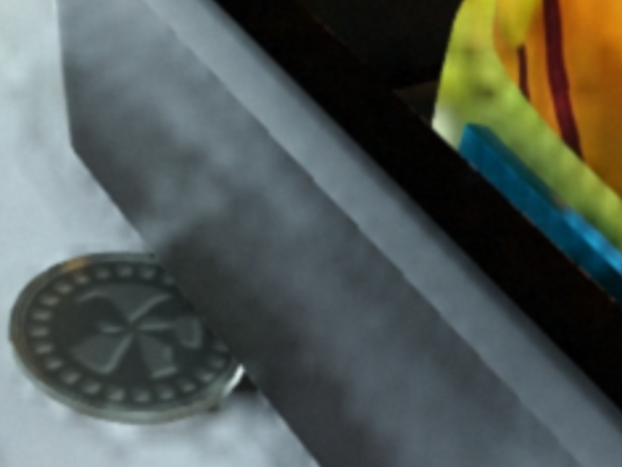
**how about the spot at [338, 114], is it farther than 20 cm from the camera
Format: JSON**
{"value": false}

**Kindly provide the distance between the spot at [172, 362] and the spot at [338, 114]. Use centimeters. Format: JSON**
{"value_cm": 6}

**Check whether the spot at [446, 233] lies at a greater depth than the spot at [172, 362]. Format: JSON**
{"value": false}

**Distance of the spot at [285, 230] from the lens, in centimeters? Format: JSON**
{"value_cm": 13}

